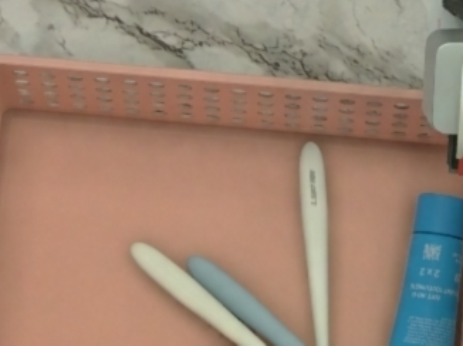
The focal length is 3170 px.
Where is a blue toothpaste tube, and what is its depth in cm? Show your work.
Pixel: (440, 261)
Endpoints: (402, 287), (458, 293)
Apparent size = sqrt((458 - 402)^2 + (293 - 287)^2) = 56 px
True size ≈ 3.1 cm
Depth = focal length * true size / apparent size = 3170 * 3.1 / 56 = 175.5 cm
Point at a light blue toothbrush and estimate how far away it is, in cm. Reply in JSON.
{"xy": [219, 288], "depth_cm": 175.1}
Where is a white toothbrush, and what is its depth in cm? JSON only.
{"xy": [318, 271], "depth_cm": 175.7}
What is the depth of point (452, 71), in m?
1.37
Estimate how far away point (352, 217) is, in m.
1.78
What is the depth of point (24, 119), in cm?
178.8
